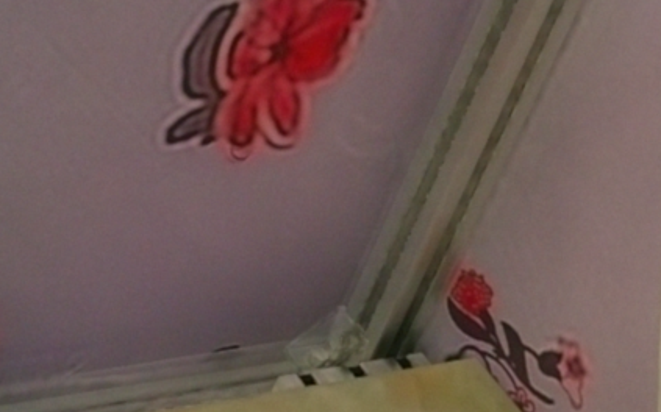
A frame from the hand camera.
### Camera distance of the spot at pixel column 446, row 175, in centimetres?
83.4 cm.

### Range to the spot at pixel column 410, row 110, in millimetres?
I'd say 838 mm.

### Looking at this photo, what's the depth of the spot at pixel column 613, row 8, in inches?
The spot at pixel column 613, row 8 sits about 31.0 in away.

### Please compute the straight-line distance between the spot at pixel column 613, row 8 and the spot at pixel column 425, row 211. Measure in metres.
Roughly 0.137 m in a straight line.

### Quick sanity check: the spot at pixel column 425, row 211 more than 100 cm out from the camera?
No.

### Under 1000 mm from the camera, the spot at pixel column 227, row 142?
Yes.

